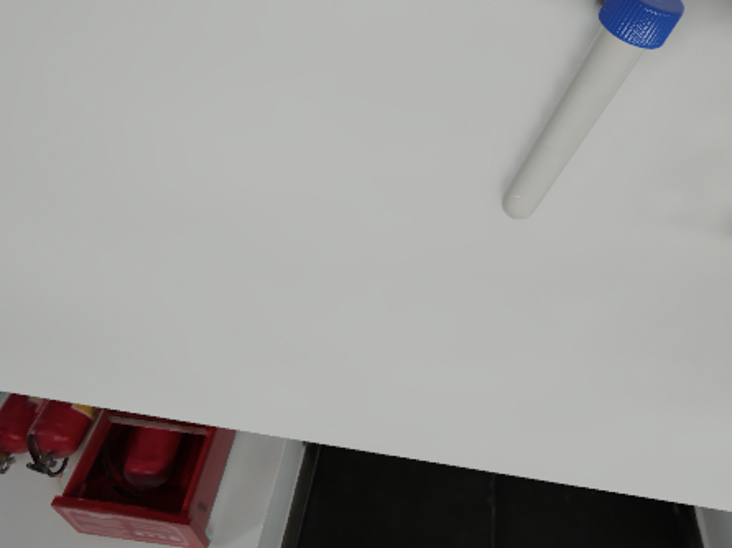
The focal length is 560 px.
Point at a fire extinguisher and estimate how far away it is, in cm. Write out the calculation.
Position in the image: (58, 423)
Edges: (34, 421), (78, 445)
Span in the image = √((78 - 34)² + (445 - 421)²) = 50 px
True span ≈ 13.8 cm
Distance = focal length · true span / span in the image = 560 · 13.8 / 50 = 154.6 cm
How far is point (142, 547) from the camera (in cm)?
158.1
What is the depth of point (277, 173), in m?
0.249
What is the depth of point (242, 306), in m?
0.330
